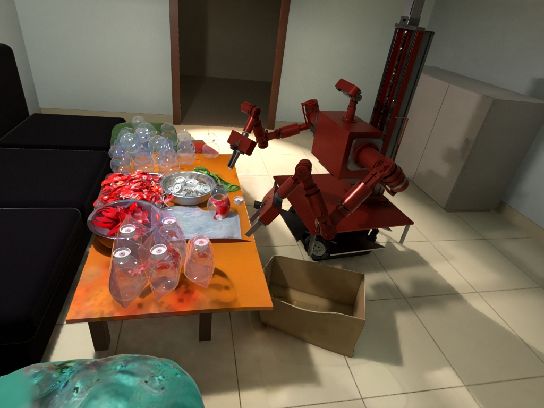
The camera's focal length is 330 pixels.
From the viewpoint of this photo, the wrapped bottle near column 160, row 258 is 3.2 ft away.
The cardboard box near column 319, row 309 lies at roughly 4.8 ft from the camera.
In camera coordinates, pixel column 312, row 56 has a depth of 10.4 ft.
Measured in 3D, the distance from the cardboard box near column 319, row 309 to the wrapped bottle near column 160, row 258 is 2.6 ft.
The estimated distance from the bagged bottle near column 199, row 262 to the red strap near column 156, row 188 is 2.0 ft.
